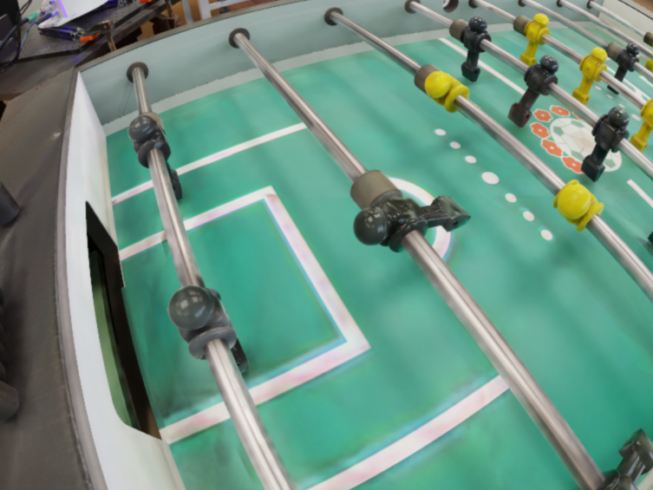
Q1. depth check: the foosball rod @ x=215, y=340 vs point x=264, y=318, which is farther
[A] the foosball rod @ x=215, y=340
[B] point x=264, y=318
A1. B

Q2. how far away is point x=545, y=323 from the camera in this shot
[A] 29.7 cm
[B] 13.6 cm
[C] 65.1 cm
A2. A

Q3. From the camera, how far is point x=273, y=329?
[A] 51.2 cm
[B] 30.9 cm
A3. B

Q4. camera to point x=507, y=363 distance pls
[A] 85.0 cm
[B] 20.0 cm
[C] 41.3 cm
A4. B

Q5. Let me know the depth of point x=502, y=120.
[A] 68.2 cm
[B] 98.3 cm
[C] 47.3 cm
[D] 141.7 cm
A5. C

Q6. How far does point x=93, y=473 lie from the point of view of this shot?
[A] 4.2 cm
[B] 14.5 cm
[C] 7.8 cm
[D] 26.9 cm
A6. B

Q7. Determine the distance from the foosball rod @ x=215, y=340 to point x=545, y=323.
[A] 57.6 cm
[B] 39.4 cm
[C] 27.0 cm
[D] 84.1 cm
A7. C

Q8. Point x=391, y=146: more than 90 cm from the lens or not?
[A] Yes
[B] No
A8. B

